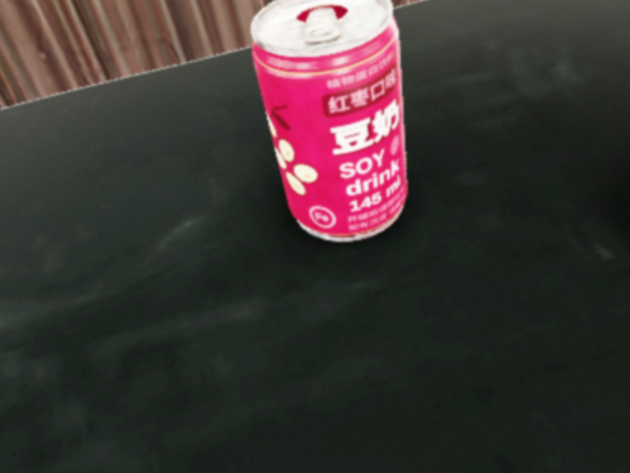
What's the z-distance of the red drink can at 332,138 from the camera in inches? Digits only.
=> 7.9
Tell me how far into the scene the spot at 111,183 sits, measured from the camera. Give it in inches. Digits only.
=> 11.5
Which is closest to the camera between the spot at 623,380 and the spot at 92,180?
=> spot at 623,380
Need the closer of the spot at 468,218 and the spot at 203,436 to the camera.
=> spot at 203,436
